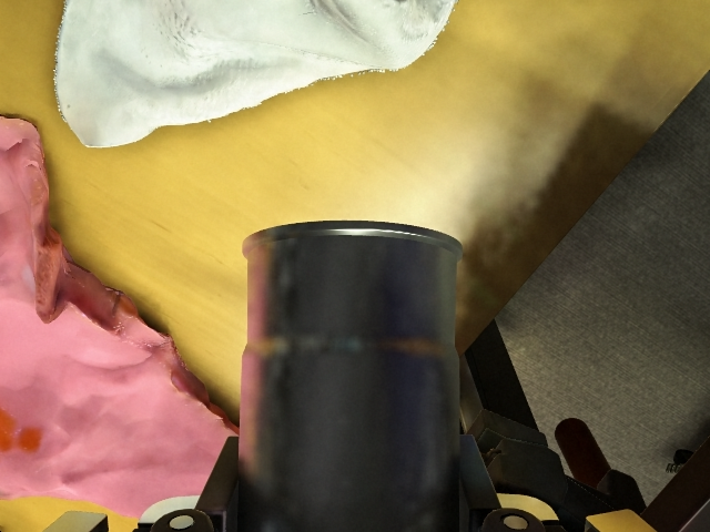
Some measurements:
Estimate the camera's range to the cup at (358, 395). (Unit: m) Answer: Around 0.132 m.
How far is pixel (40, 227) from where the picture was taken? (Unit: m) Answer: About 0.317 m.
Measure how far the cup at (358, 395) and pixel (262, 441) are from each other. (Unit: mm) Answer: Roughly 25 mm.
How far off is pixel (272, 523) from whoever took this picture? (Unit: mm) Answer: About 131 mm.
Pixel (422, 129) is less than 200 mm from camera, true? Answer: no
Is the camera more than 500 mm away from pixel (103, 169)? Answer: no
